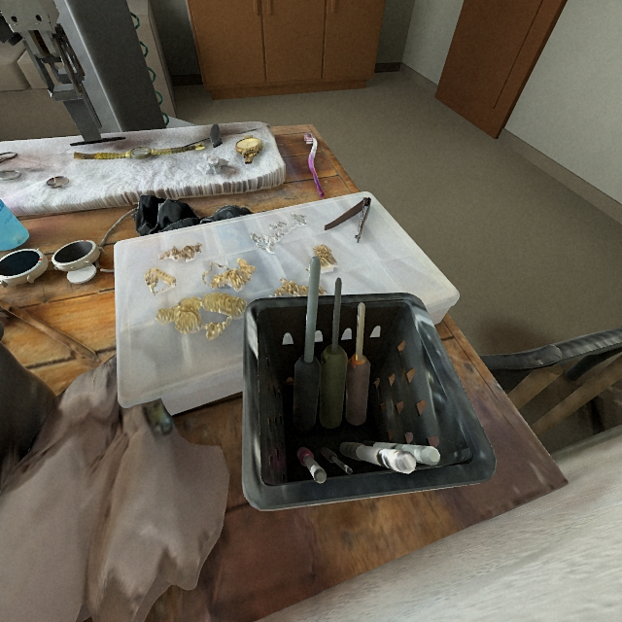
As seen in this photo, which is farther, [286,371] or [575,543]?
[286,371]

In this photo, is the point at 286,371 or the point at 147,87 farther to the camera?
the point at 147,87

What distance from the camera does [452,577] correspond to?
0.403ft

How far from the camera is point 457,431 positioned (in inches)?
5.69

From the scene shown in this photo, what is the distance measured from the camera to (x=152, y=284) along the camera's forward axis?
271mm

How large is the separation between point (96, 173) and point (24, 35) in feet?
0.477

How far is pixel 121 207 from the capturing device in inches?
16.21

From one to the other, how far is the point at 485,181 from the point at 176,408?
2130mm

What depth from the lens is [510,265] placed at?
1391mm

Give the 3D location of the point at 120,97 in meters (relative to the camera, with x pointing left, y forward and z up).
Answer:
(0.465, 0.753, 0.522)

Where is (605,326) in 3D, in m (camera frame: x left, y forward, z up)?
(-1.152, 1.202, -0.059)

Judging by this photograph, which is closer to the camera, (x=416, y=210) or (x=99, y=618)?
(x=99, y=618)

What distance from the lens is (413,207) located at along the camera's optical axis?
5.380 feet

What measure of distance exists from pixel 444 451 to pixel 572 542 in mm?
53

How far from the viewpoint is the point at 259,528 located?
20.6 cm

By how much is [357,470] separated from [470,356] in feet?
0.504

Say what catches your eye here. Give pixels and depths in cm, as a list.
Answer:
- clear organiser box (154, 349): 23.4 cm
- white towel (97, 177): 42.2 cm
- black chair (602, 345): 39.4 cm
- gold jewelry (236, 305): 26.0 cm
- gold watch (135, 155): 45.0 cm

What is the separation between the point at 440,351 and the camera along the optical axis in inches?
6.35
